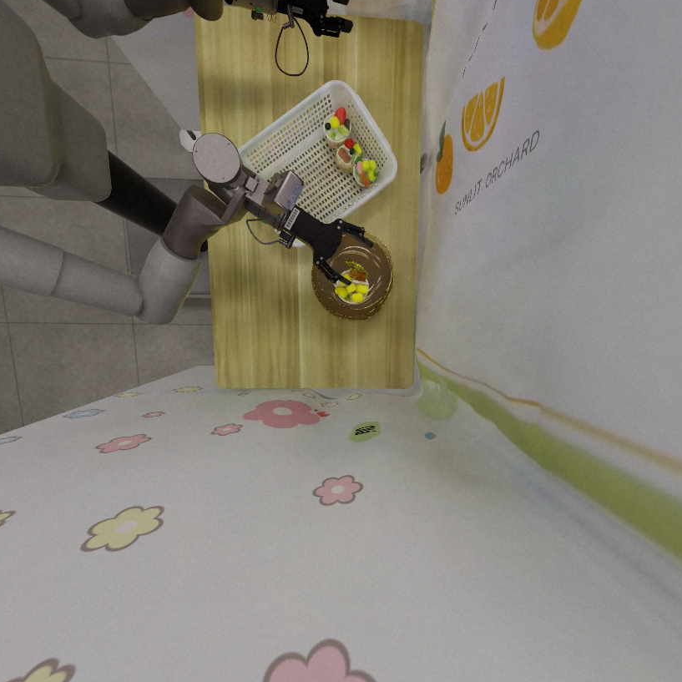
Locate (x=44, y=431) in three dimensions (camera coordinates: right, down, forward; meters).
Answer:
(-0.571, 0.181, 0.571)

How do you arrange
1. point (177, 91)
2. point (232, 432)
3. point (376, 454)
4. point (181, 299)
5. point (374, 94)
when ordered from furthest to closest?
point (177, 91)
point (374, 94)
point (181, 299)
point (232, 432)
point (376, 454)

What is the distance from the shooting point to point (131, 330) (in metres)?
1.569

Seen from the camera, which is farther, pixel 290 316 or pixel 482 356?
pixel 290 316

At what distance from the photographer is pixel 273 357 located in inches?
34.24

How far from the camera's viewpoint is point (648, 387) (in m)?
0.195

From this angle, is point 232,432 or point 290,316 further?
point 290,316

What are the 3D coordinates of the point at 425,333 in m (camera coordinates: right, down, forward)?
(0.220, -0.013, 0.744)

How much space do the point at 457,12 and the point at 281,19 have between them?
0.506 m

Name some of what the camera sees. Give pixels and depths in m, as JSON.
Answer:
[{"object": "white plastic basket", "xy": [338, 88], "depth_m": 0.742}, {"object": "cupcake", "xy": [341, 124], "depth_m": 0.768}]

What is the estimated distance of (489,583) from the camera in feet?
0.682

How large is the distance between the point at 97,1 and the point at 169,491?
89.5 centimetres

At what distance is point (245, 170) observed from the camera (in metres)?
0.483

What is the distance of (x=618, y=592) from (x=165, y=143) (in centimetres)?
203.7

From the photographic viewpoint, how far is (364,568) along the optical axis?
228 mm

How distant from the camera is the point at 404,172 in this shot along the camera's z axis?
0.853 meters

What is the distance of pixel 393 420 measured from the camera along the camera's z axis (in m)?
0.581

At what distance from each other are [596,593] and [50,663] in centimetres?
37.5
